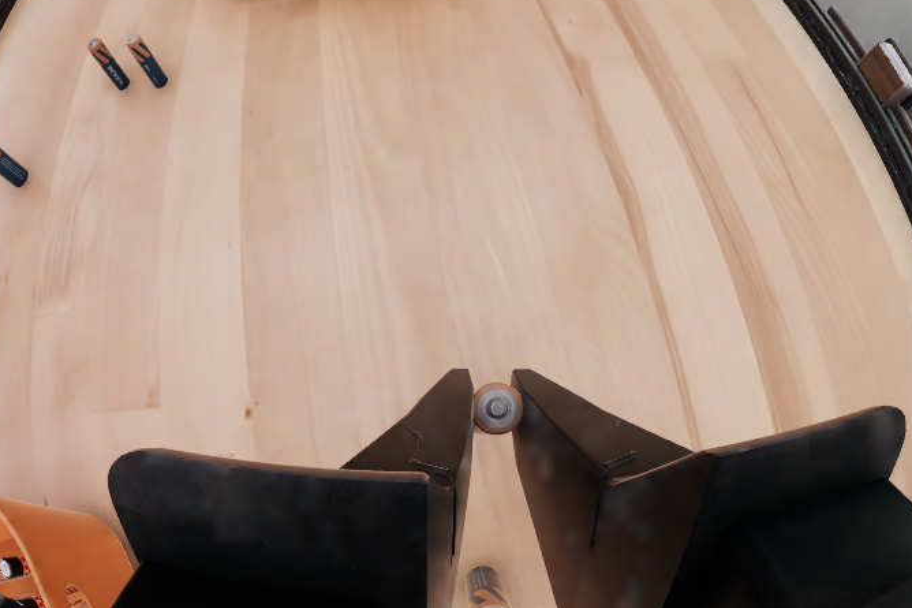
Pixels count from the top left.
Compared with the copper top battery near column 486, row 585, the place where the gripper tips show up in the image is higher.
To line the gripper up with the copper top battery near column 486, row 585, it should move 0.004 m right and 0.093 m down.
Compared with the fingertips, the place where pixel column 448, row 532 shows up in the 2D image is lower.
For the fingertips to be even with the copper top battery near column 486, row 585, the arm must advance 0.018 m.
